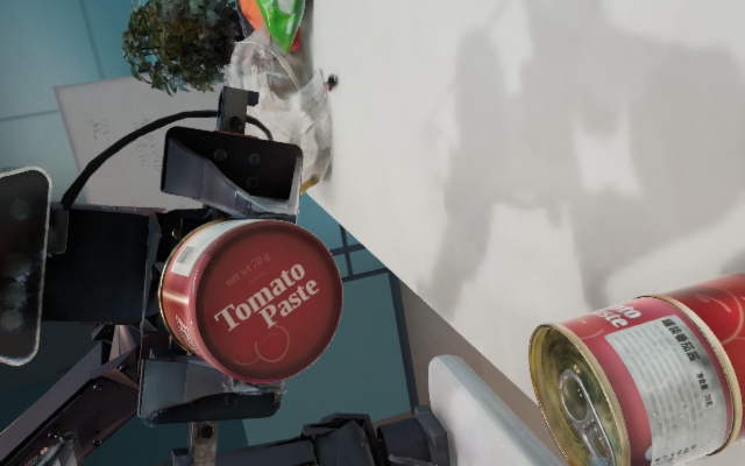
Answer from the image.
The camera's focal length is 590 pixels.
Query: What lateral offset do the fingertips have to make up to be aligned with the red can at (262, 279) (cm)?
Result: left by 2.8 centimeters
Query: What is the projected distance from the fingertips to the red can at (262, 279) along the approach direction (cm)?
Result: 8.7 centimeters
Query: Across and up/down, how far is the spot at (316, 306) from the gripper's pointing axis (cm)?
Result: left by 1.3 centimeters, down by 2.2 centimeters
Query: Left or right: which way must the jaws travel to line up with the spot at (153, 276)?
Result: left
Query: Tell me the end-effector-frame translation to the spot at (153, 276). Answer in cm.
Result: left by 9.3 centimeters, down by 4.6 centimeters, forward by 15.2 centimeters
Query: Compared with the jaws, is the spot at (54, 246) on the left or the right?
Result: left
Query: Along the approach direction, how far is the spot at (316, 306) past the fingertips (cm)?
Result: 9.2 centimeters
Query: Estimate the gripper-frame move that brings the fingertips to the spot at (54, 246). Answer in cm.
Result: left by 12.5 centimeters, down by 2.5 centimeters, forward by 13.9 centimeters
